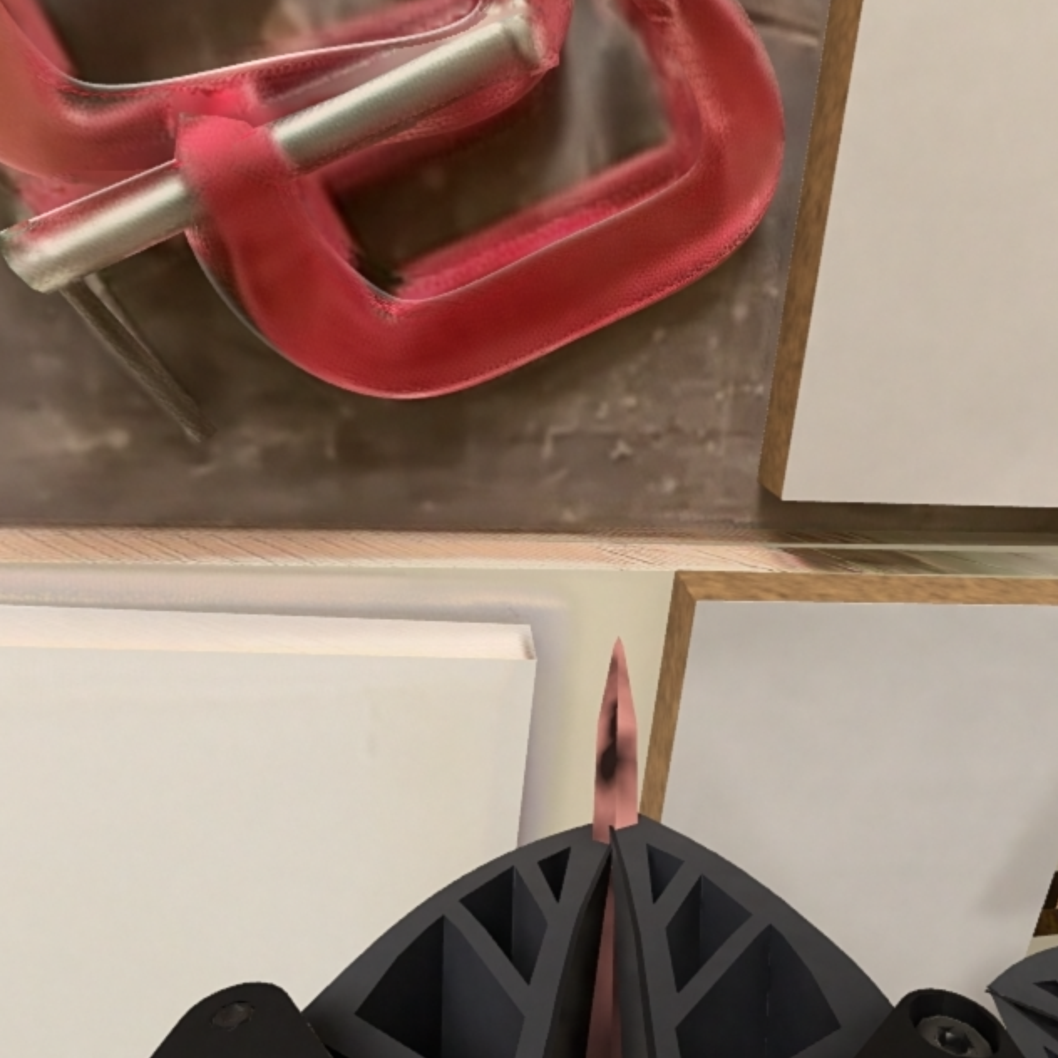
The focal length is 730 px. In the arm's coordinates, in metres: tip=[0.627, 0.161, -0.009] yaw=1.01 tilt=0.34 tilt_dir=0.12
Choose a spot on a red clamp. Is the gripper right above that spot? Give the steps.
Red clamp: at (375, 350)
Going straight down, the gripper lands at: (558, 642)
Error right in the image ≈ -0.036 m
Error up in the image ≈ 0.067 m
Image right, in the arm's axes = (cos(yaw), sin(yaw)) = (cos(1.01), sin(1.01)) = (0.532, 0.847)
Image up, in the arm's axes = (-sin(yaw), cos(yaw)) = (-0.847, 0.532)
Move = error right × image right + error up × image up = -0.036 × (0.532, 0.847) + 0.067 × (-0.847, 0.532) = (-0.076, 0.005) m
Target = tip + move = (0.627, 0.161) + (-0.076, 0.005) = (0.551, 0.166) m
Length of the move = √((-0.076)² + 0.005²) = 0.076 m
Lined up (within 0.02 m)? 0.076 ≥ 0.02, so no
